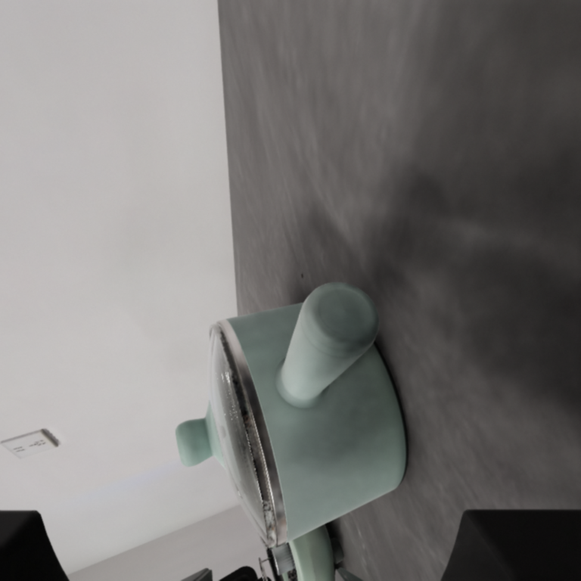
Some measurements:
Let me know the depth of the mint green pot at pixel <320, 473>.
Answer:
198 millimetres
Depth of the clear pot lid at pixel <240, 452> from the viewer?
Answer:
202 millimetres
Under 130 millimetres from the camera, the spot at pixel <409, 407>? Answer yes or no.
Answer:
No
